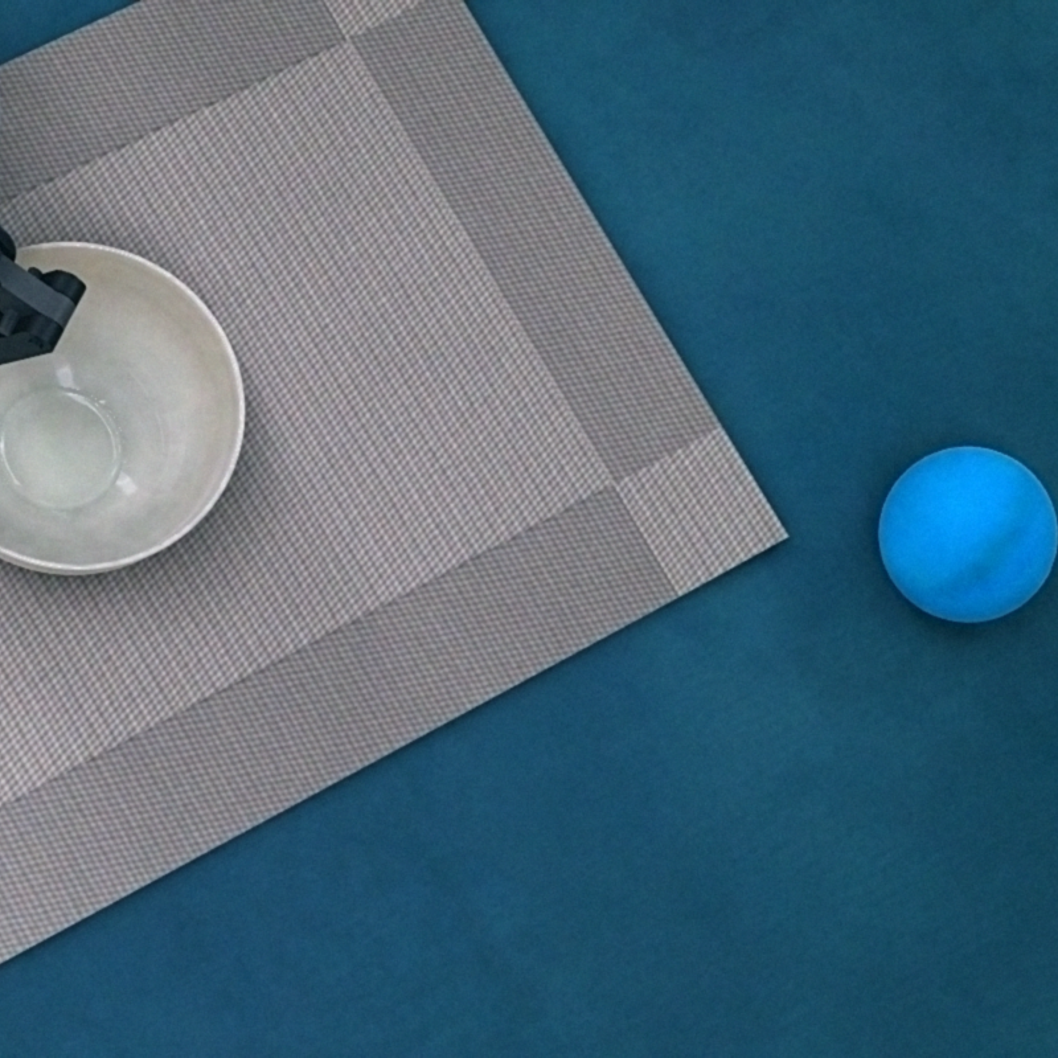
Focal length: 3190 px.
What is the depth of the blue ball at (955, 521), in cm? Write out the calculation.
Real size ≈ 6.4 cm
Endpoints: (905, 472), (1031, 597)
Size in pixels = sqrt((1031 - 905)^2 + (597 - 472)^2) = 177 px
Depth = focal length * real size / size in pixels = 3190 * 6.4 / 177 = 115.3 cm
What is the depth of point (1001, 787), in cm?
117.7
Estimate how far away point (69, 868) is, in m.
1.119
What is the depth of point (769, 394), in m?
1.207
